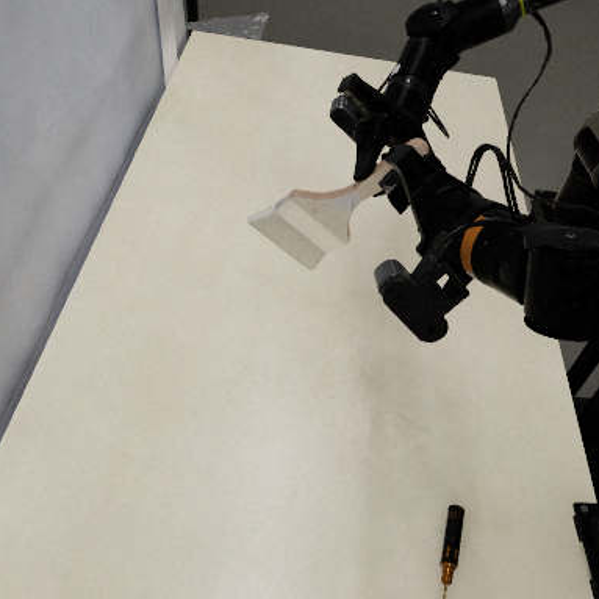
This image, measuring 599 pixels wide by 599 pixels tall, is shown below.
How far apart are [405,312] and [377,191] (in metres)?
0.23

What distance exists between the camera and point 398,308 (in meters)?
0.49

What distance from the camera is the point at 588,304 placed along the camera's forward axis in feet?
1.20

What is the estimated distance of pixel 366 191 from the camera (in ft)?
2.24

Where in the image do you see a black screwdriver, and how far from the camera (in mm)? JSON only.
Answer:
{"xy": [446, 579], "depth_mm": 620}

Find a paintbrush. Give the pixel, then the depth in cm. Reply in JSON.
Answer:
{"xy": [296, 222], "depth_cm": 73.5}

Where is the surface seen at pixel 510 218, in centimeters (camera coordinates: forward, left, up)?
(43.8, -15.7, 6.0)

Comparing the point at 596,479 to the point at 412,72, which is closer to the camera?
the point at 412,72

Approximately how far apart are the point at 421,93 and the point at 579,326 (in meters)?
0.42

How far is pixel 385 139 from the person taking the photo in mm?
673

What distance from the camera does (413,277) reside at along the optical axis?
0.49 m

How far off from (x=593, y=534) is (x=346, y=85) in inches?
22.34

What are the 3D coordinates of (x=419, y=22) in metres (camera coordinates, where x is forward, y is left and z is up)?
(0.737, -0.149, 0.335)

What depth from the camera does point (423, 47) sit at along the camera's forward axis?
0.72 metres

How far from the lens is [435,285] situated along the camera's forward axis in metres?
0.47

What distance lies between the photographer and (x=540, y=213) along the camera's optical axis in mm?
1023

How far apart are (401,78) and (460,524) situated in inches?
20.03
